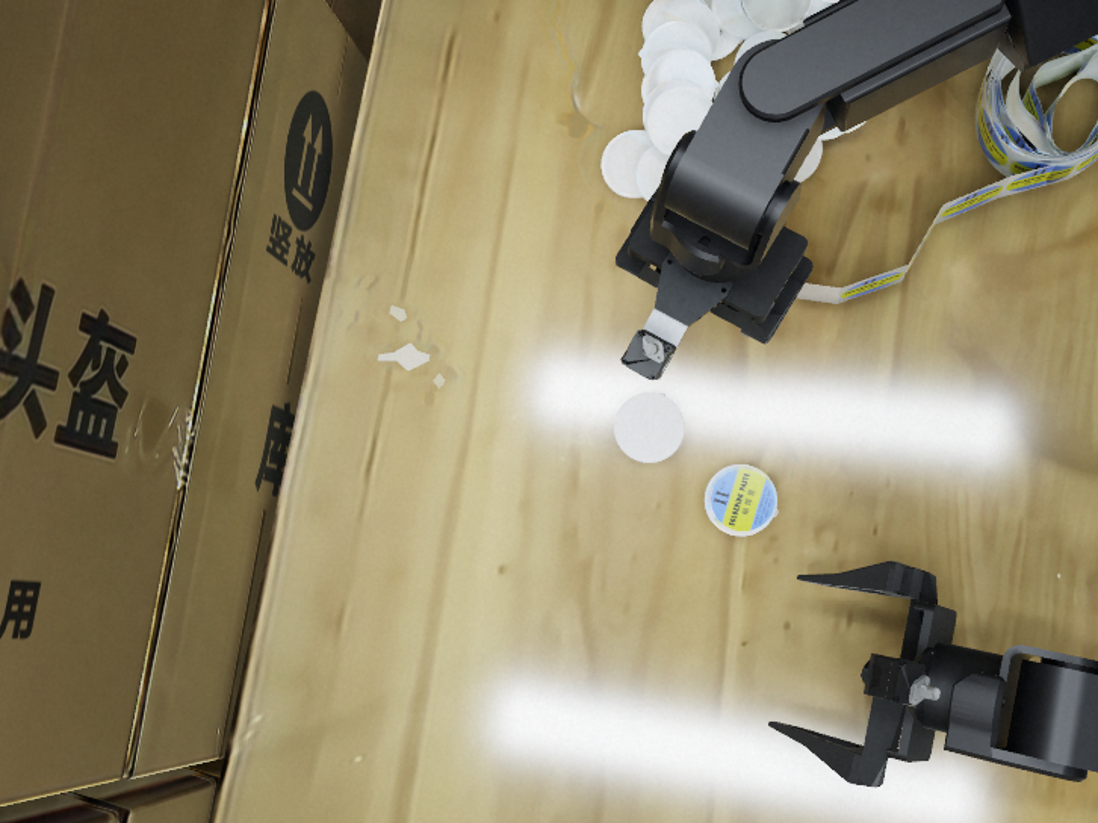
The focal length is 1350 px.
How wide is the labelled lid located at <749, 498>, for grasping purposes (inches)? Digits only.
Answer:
2
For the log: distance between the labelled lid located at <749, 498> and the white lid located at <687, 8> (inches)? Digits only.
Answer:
15
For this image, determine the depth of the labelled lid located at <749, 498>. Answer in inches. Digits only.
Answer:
40
